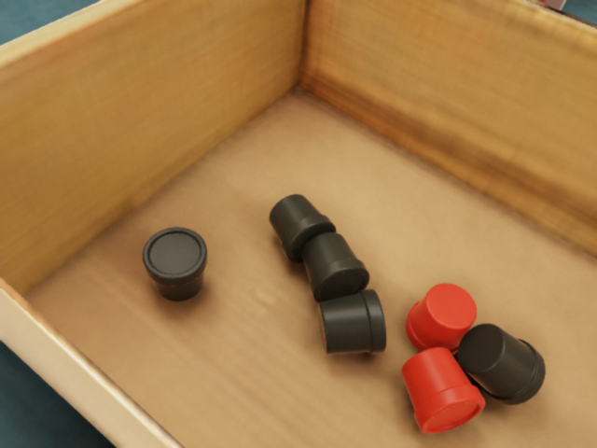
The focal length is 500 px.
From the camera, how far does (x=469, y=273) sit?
280 millimetres

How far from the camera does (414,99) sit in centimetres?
31.1

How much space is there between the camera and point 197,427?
8.59 inches

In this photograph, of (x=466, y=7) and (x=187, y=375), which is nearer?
(x=187, y=375)

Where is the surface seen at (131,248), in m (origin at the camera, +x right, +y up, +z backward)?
(-0.089, -0.013, -0.270)

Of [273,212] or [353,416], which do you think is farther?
[273,212]

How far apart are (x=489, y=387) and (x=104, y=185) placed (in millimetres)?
208

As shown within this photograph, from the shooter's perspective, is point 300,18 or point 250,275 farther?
point 300,18

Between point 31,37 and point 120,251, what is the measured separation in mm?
115

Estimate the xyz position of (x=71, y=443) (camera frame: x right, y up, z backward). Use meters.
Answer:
(-0.096, -0.093, -0.213)

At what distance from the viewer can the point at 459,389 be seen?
0.207 meters

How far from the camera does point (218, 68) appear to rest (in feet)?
0.931

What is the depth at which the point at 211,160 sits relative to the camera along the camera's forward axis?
31.4 centimetres

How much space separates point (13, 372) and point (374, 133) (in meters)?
0.250

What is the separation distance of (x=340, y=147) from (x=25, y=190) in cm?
18.9

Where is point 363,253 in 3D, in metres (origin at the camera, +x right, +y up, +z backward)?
(0.036, -0.016, -0.282)

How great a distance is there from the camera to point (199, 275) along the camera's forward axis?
238mm

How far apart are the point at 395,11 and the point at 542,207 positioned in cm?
14.3

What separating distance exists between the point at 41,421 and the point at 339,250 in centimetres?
15.2

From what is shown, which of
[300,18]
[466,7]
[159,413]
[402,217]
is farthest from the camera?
[300,18]

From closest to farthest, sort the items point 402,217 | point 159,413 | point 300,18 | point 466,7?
point 159,413
point 466,7
point 402,217
point 300,18

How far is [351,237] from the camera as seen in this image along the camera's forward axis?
28.8cm

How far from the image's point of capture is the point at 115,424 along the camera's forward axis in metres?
0.157
